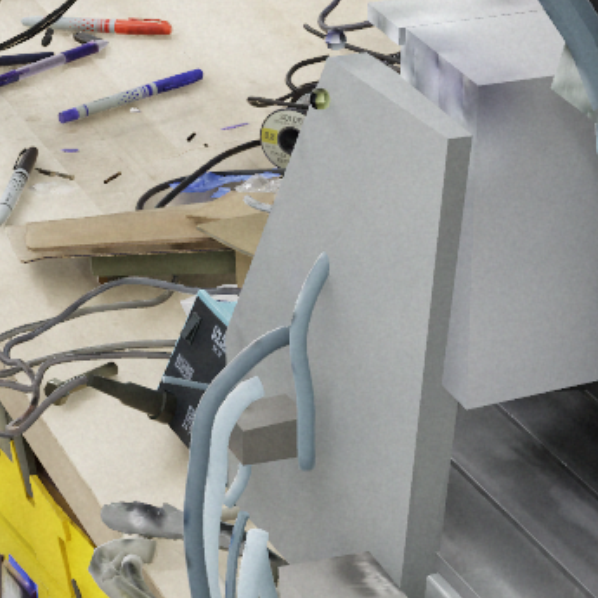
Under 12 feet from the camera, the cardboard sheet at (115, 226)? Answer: yes
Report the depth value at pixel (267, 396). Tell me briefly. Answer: Somewhere near 5.3 feet.
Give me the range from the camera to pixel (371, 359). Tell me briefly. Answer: It's about 4.9 feet away.
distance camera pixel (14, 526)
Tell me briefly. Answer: Its depth is about 7.0 feet.
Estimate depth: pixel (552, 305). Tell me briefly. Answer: About 4.7 feet.
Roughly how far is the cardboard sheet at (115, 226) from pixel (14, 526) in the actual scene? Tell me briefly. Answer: 0.8 feet
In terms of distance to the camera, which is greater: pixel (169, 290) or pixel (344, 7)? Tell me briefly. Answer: Pixel (344, 7) is more distant.
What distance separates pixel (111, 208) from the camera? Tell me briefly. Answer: 7.2 feet, roughly.
